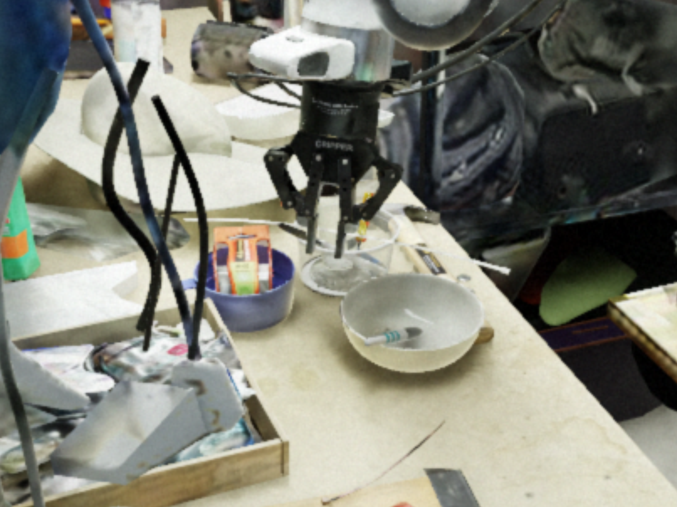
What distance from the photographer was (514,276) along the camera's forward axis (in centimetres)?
218.8

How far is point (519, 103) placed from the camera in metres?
2.011

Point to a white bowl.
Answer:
(462, 323)

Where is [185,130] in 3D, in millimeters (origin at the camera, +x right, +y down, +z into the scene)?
(-185, -150, 1328)

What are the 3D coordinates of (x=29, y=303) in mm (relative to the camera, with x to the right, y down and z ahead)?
(-321, 51, 1147)

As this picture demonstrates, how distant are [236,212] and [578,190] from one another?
91.8 centimetres

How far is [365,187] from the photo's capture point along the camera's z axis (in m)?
1.383

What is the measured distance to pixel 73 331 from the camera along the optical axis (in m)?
1.076

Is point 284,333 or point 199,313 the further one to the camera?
point 284,333

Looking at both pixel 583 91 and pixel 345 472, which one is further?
pixel 583 91

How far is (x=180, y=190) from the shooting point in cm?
127.3

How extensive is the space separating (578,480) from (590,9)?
1274 mm

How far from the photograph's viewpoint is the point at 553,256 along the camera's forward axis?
2470 mm

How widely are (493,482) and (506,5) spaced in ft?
5.606

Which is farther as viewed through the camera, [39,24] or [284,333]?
[284,333]

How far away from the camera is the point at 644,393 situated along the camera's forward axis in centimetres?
236.7

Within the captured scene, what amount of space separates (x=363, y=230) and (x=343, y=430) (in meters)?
0.292

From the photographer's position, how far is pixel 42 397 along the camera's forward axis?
64.0cm
